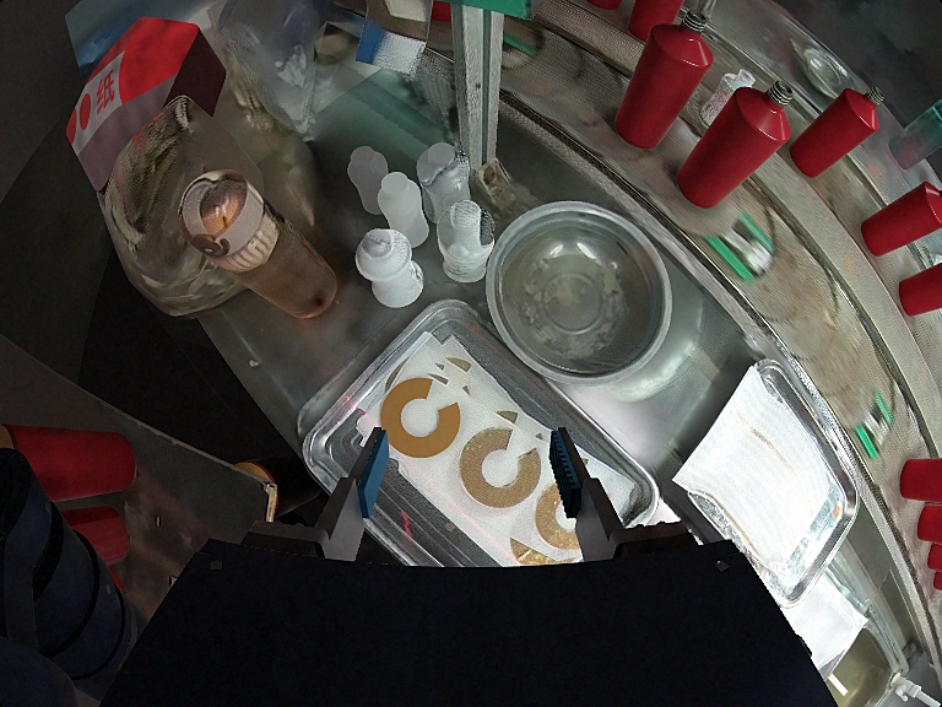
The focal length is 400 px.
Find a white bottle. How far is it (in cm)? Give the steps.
Pixel: (393, 257)
Edges: (367, 278), (411, 256)
Span in the image = √((411 - 367)² + (278 - 256)²) = 49 px
Real span ≈ 4.7 cm
Depth = focal length × real span / span in the image = 400 × 4.7 / 49 = 38.4 cm
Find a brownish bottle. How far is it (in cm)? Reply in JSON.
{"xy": [243, 221], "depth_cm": 24.7}
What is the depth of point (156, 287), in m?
0.35
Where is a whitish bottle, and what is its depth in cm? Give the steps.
Pixel: (466, 263)
Edges: (438, 241), (494, 241)
Span in the image = 494 - 438 = 56 px
Real span ≈ 5.4 cm
Depth = focal length × real span / span in the image = 400 × 5.4 / 56 = 38.6 cm
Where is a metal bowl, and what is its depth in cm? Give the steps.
Pixel: (577, 296)
Edges: (510, 224), (647, 361)
Span in the image = √((647 - 510)² + (361 - 224)²) = 194 px
Real span ≈ 20.6 cm
Depth = focal length × real span / span in the image = 400 × 20.6 / 194 = 42.5 cm
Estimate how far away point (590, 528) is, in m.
0.13
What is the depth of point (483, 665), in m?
0.07
